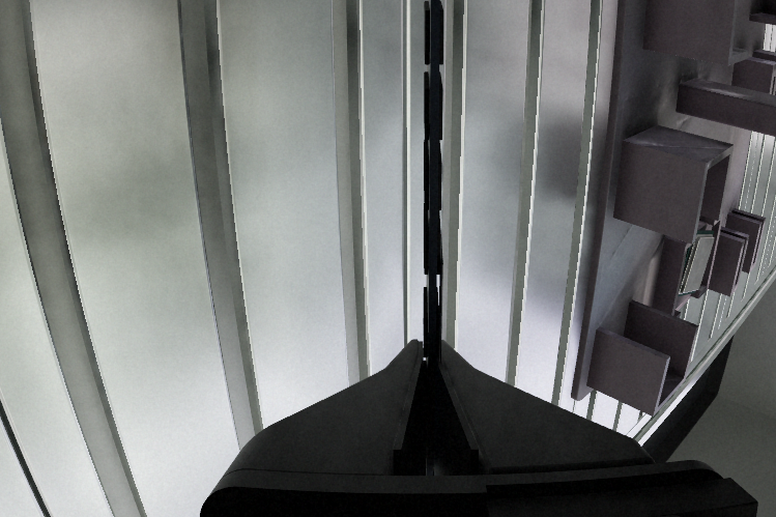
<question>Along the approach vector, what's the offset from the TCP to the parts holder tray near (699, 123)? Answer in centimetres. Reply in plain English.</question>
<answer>In the pointing direction, the distance still to close between the jaws and the parts holder tray is 19.2 cm.</answer>
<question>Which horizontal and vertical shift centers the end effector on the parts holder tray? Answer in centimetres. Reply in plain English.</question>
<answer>The in-plane displacement between the gripper axis and the parts holder tray amounts to 14.8 cm right and 7.6 cm up.</answer>
